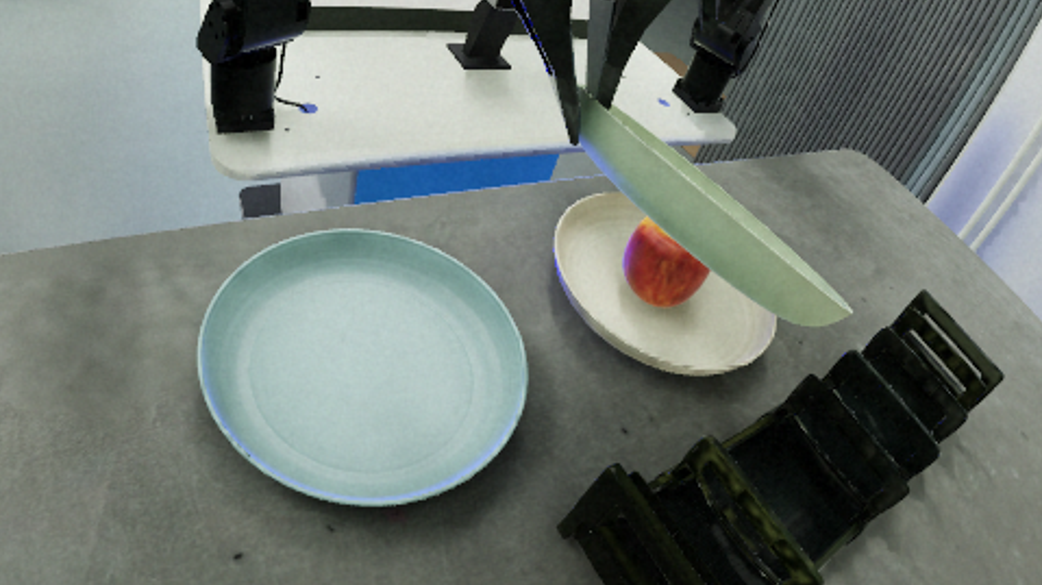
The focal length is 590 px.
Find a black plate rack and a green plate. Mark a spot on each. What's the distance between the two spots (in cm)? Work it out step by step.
Black plate rack: at (705, 549), depth ~ 30.2 cm
Green plate: at (664, 188), depth ~ 23.5 cm
Difference in the image plane ~ 21.2 cm
Depth difference = 30.2 - 23.5 = 6.7 cm
Straight-line distance = sqrt(difference in the image plane**2 + depth difference**2) = sqrt(21.2**2 + 6.7**2) = 22.2 cm
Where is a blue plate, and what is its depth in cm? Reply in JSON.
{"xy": [312, 372], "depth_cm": 32.3}
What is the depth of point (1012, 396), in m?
0.53
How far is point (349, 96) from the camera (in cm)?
56.5
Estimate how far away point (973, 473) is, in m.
0.42
